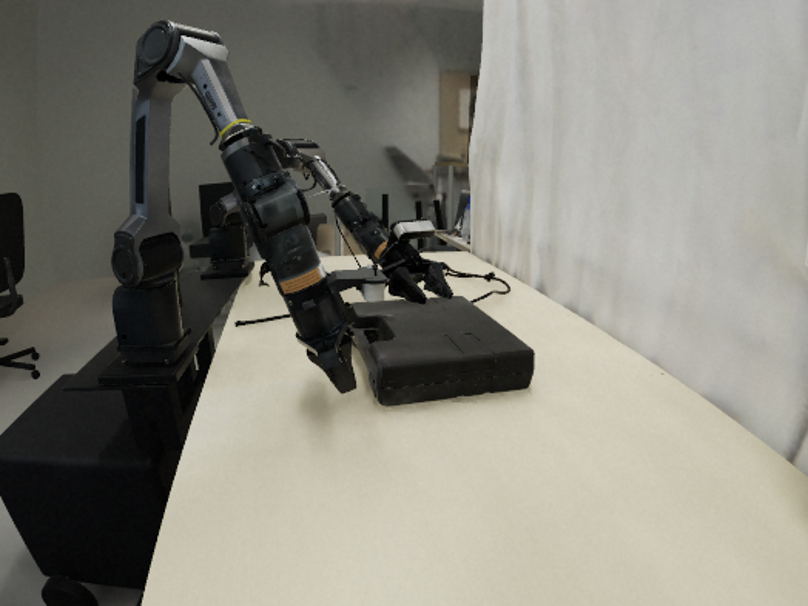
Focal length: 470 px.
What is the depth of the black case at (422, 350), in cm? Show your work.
Physical span ~ 22.2 cm
Edges: (361, 355), (525, 342)
Span in the image = sqrt((525 - 361)**2 + (355 - 342)**2) = 165 px
Depth = focal length * physical span / span in the image = 470 * 22.2 / 165 = 63.2 cm
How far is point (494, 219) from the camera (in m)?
1.258
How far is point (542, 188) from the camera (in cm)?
102.7
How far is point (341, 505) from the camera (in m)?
0.410
